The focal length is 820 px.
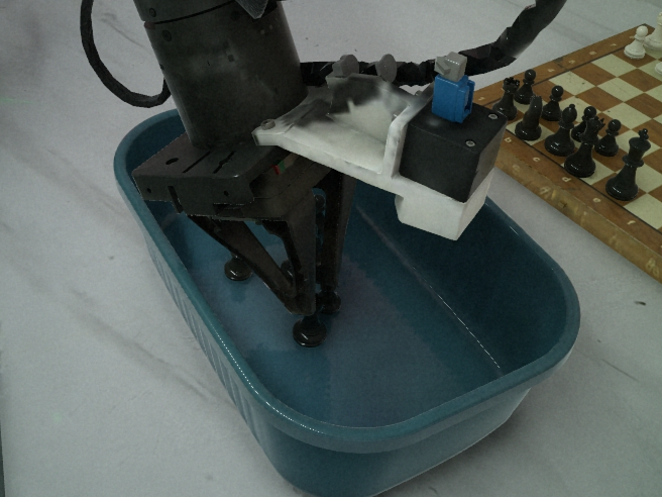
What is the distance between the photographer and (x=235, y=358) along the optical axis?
1.105 ft

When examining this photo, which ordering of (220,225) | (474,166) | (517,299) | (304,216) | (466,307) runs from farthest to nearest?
(466,307) > (517,299) > (220,225) > (304,216) > (474,166)

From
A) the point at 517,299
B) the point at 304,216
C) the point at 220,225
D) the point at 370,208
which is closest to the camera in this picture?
the point at 304,216

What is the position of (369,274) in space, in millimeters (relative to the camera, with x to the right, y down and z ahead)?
(22, 15, 472)

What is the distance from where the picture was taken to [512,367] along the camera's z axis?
0.420 metres

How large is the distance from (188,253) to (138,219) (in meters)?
0.075

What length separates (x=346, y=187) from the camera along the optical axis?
382 mm

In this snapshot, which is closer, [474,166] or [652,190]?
[474,166]

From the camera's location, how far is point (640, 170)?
544 millimetres

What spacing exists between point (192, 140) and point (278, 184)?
0.162ft

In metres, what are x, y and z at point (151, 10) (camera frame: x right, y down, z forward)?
(-0.069, -0.092, 0.319)

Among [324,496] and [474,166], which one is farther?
[324,496]

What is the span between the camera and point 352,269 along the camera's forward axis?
474 millimetres

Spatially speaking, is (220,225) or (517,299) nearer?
(220,225)

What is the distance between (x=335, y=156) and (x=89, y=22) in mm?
117

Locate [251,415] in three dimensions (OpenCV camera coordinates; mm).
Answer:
(-35, 74, 364)

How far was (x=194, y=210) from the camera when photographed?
341 mm

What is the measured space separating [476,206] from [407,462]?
11.3 centimetres

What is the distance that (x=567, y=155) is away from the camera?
1.795 ft

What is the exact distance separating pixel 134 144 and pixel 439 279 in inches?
7.22

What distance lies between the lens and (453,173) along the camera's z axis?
0.305 m

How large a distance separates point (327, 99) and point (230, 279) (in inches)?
5.87

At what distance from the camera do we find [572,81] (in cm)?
62.2
